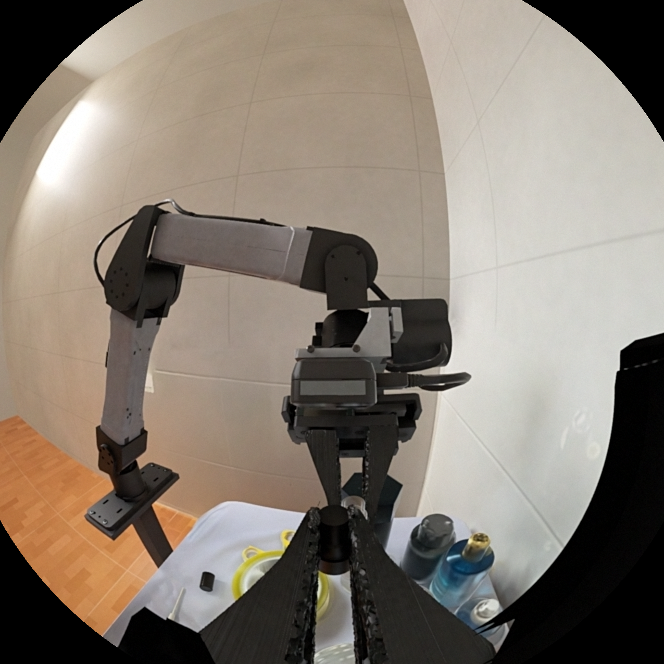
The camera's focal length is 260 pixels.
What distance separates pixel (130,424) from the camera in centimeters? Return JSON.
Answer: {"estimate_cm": 28.2}
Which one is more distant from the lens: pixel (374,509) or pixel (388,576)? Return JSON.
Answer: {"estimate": "pixel (374,509)"}
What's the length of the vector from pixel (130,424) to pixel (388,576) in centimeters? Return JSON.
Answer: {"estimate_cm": 39.0}
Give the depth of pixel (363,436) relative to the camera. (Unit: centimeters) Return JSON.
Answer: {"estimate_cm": 17.7}
